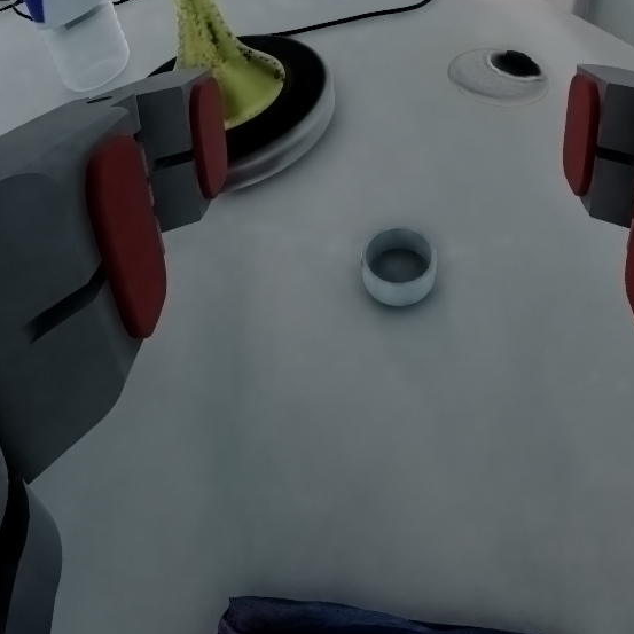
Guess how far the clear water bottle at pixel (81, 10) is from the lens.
26.2 cm.
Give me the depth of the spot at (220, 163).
13.1 cm.
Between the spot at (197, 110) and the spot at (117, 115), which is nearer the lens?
The spot at (117, 115).
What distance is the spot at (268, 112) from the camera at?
24.3 cm.
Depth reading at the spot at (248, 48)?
24.4 cm.
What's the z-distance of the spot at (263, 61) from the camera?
24.7 cm.
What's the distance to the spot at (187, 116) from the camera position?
10.5 cm.
